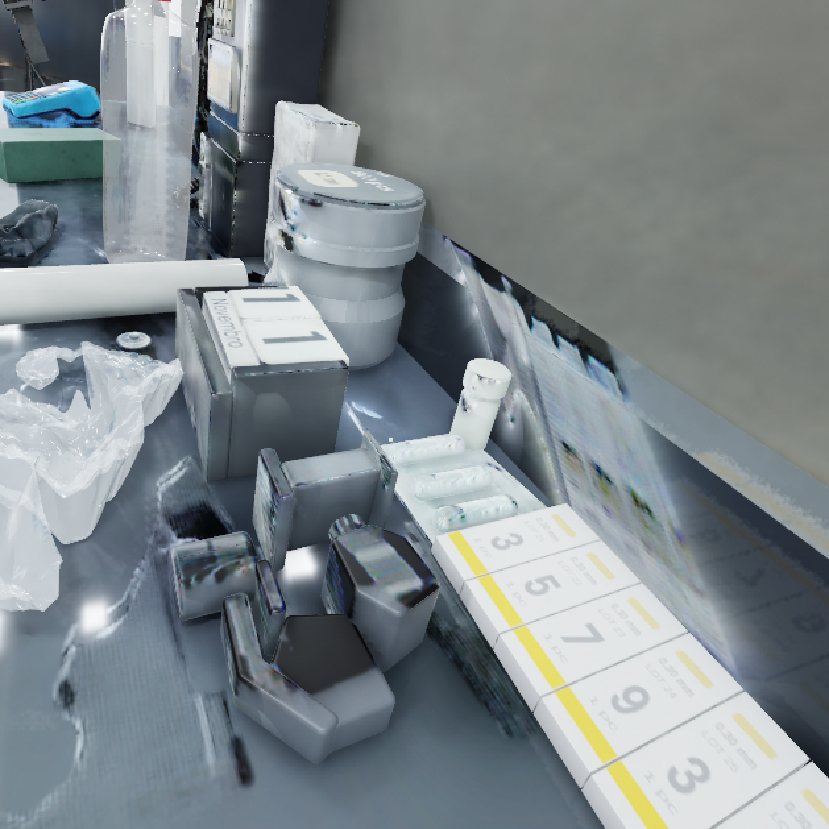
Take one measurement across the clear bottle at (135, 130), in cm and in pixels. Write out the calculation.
Actual size ~ 7.8 cm
Opposite edges: (103, 130), (193, 130)
Apparent size = 193 - 103 = 90 px
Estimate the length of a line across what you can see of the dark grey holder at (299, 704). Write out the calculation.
Actual size ~ 11.8 cm
Opposite edges: (255, 494), (392, 707)
Apparent size = sqrt((392 - 255)**2 + (707 - 494)**2) = 253 px
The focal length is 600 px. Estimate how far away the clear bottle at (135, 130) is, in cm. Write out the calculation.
Depth = focal length * actual size / apparent size = 600 * 7.8 / 90 = 52.0 cm
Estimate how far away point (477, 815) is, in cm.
21.8
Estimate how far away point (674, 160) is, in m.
0.281
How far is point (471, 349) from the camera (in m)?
0.441
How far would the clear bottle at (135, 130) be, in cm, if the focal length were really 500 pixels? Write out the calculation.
Depth = focal length * actual size / apparent size = 500 * 7.8 / 90 = 43.3 cm
